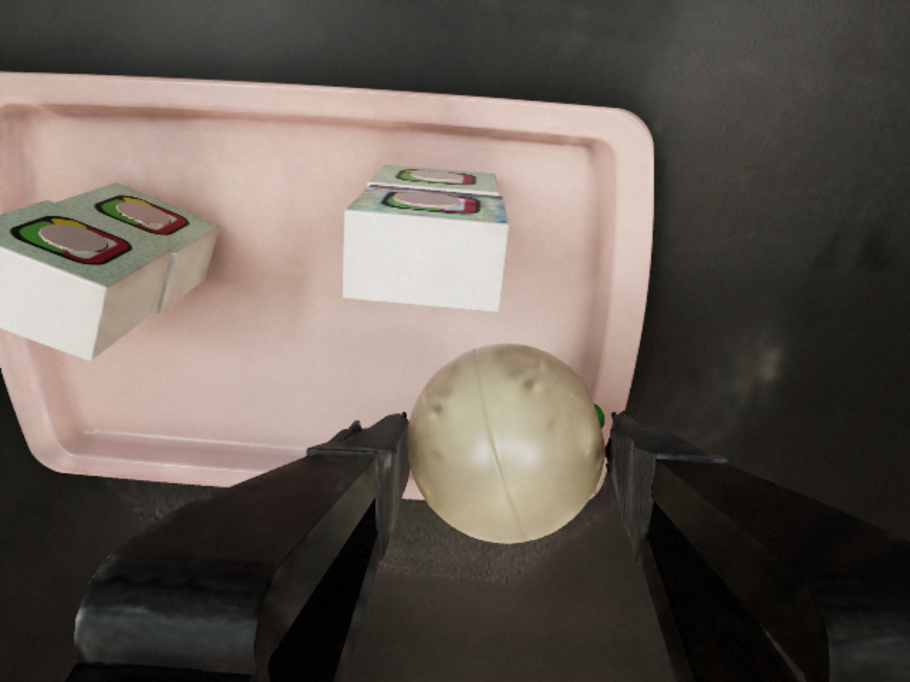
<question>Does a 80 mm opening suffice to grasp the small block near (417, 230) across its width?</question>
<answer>yes</answer>
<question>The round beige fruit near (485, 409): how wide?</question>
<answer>39 mm</answer>
